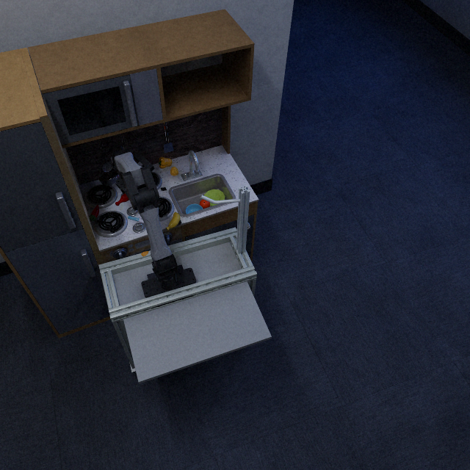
(1) What's the actual width of the microwave door at (77, 102) (feet)? Digits only.
Solution: 0.9
(2) Tell me how far into the scene the microwave door at (77, 102) sits, measured from the camera. [feet] Digits only.
Solution: 4.7
